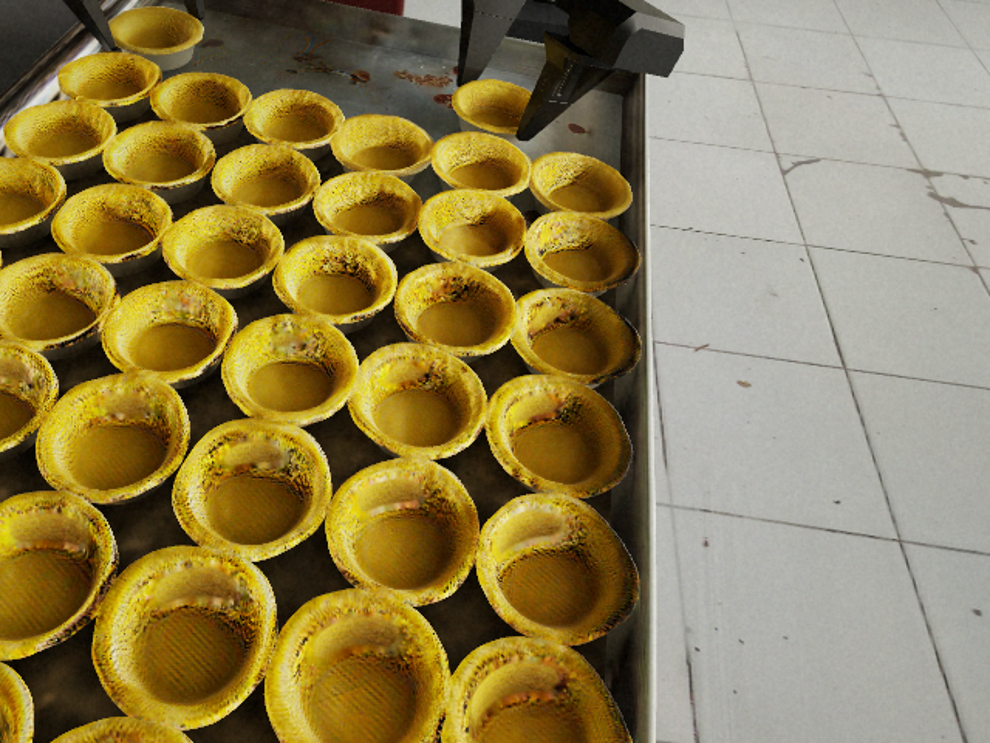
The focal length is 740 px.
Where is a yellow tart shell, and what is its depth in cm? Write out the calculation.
Position in the image: (579, 177)
Opposite edges: (529, 180), (631, 190)
Apparent span = √((631 - 529)² + (190 - 180)²) = 102 px
Actual span ≈ 6.4 cm
Distance = focal length × actual span / apparent span = 740 × 6.4 / 102 = 46.4 cm
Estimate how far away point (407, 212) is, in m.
0.43
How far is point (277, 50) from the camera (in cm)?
55.4
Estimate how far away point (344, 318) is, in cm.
36.1
